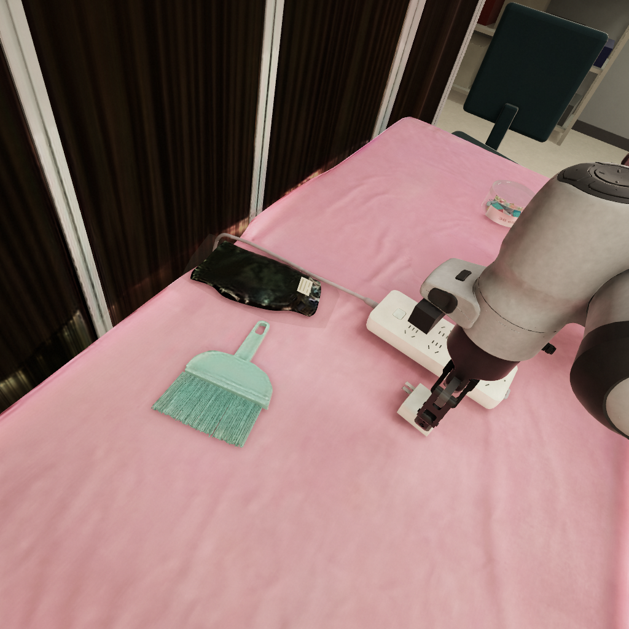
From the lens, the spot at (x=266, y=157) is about 127.6 centimetres away.
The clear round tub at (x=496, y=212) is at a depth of 95.1 centimetres.
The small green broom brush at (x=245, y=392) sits 55.1 centimetres from the camera.
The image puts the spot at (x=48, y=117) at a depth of 78.0 centimetres.
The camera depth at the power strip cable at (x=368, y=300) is 69.6 centimetres.
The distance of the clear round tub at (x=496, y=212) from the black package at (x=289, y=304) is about 57.8 centimetres.
